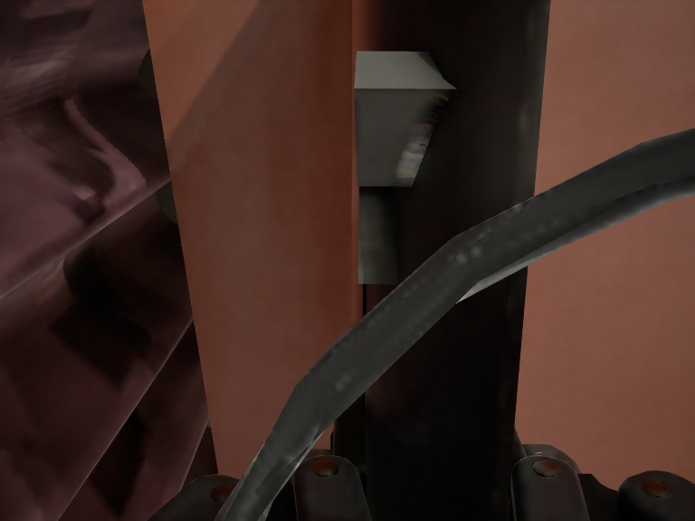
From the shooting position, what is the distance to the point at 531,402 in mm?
550

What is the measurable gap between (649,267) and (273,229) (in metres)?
0.258

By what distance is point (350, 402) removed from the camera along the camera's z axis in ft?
0.252

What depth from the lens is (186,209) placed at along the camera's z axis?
1.686ft

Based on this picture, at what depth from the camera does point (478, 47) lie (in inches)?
4.17

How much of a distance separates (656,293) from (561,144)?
0.415 ft

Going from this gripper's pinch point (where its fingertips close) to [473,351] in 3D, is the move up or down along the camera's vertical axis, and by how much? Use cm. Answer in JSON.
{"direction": "up", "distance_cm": 2.4}

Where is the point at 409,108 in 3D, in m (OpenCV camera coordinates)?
(0.009, -0.023, 0.113)

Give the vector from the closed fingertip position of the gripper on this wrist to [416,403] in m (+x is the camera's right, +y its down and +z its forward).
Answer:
(-0.004, -0.013, -0.053)

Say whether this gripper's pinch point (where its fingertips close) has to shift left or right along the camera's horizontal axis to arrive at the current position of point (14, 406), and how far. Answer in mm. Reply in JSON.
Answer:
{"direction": "left", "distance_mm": 205}

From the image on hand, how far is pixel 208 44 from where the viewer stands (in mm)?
482

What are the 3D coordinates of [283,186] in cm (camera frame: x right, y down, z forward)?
(-4.3, -4.9, 50.8)

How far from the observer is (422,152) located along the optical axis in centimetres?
12.0

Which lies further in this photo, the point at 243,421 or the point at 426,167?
the point at 243,421

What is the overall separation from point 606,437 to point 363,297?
1.498ft

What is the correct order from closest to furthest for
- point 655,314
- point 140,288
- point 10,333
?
1. point 10,333
2. point 655,314
3. point 140,288

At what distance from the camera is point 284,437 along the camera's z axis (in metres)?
0.078

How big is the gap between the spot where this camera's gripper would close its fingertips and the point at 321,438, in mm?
388

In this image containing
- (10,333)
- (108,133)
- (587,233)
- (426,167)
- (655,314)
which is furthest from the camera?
(108,133)

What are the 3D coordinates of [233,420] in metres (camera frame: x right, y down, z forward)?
(-0.084, 0.118, 0.559)

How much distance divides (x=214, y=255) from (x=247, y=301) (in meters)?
0.040

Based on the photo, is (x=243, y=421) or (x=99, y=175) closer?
(x=99, y=175)

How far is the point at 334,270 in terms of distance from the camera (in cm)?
52.4

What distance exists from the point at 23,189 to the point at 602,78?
1.167 ft

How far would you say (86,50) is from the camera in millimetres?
583

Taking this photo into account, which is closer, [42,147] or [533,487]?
[533,487]

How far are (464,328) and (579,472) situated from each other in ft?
0.176
